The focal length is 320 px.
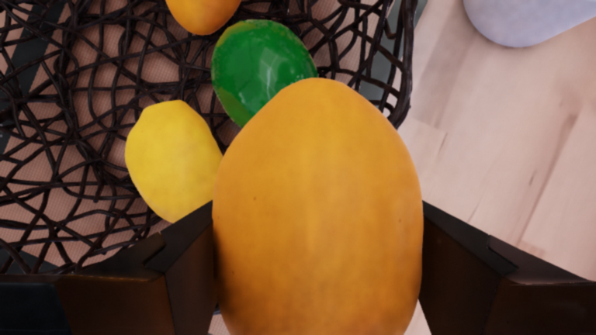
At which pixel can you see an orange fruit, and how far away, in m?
(278,205), 0.063 m

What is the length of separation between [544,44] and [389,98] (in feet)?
0.443

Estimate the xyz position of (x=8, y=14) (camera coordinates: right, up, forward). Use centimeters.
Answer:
(-21.2, 11.2, 23.2)

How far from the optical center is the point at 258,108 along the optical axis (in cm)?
19.6

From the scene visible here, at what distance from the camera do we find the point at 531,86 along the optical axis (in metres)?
0.265

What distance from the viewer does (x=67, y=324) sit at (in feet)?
0.119

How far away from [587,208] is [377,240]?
307mm

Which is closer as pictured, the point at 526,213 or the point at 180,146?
the point at 180,146

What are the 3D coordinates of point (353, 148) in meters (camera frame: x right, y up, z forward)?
(0.011, 0.004, 0.066)

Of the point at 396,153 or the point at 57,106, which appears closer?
the point at 396,153

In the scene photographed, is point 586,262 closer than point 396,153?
No

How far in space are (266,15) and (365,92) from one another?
0.102 m

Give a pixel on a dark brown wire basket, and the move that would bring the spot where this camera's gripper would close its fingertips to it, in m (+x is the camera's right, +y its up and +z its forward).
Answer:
[81, 16], offset (-0.185, 0.139, 0.152)

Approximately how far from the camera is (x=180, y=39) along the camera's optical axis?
0.835 ft

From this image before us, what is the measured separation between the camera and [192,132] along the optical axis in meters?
0.205

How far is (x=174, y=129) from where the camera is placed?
20.1cm

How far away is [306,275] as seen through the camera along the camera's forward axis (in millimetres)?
61

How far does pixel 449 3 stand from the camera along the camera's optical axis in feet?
0.867

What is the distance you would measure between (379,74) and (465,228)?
0.208 m
